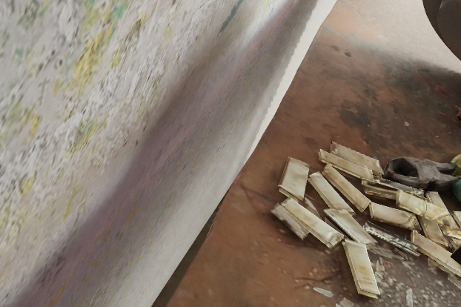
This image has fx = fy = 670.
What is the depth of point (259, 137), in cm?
136.7
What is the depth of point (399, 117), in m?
0.571
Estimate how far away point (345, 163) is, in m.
0.471
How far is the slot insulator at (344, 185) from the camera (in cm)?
47.4
